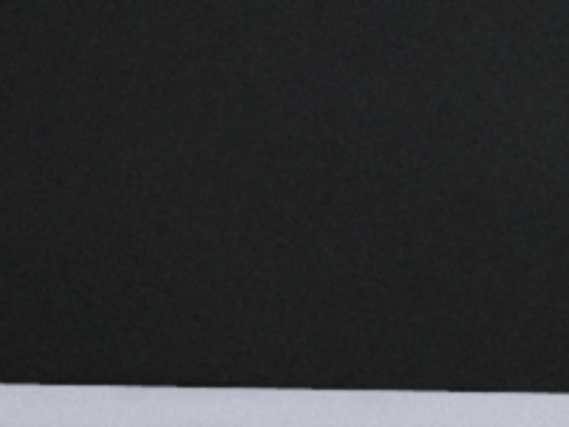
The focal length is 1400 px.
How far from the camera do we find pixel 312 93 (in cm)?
23.7

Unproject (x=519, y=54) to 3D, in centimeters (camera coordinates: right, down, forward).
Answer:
(4.0, -2.7, 23.7)

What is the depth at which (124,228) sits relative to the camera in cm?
23.3

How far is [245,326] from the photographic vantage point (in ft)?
0.744

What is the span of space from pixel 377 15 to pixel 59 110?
0.056 m

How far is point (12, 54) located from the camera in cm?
24.3

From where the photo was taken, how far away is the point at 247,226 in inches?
9.11

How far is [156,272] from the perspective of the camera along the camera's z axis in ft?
0.755

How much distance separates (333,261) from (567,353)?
41mm

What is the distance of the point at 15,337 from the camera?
22.8 centimetres

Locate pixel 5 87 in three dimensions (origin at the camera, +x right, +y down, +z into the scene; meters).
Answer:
(-0.046, -0.021, 0.241)

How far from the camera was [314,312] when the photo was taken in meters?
0.227

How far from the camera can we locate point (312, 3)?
0.242 meters

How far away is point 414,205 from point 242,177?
29mm

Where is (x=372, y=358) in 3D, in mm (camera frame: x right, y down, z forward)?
(14, 23, 224)
